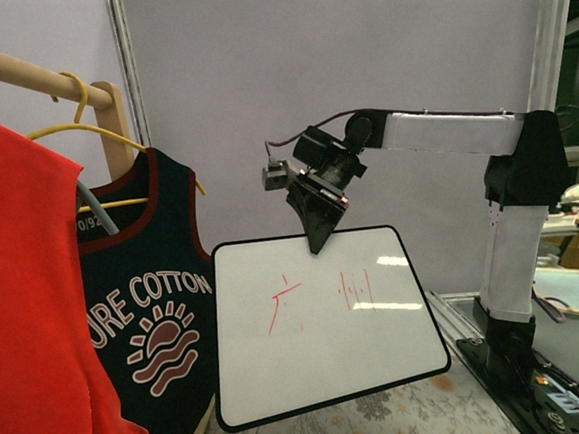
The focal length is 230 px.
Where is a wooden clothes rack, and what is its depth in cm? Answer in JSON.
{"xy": [13, 66], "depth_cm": 25.0}
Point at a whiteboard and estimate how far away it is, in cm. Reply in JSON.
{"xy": [301, 348], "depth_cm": 28.8}
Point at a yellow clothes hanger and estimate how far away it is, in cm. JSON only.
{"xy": [33, 136], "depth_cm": 29.4}
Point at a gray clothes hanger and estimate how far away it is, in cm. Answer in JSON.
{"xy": [113, 229], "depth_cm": 22.0}
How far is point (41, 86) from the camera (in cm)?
28.0
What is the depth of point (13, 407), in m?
0.138
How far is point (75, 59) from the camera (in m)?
0.482
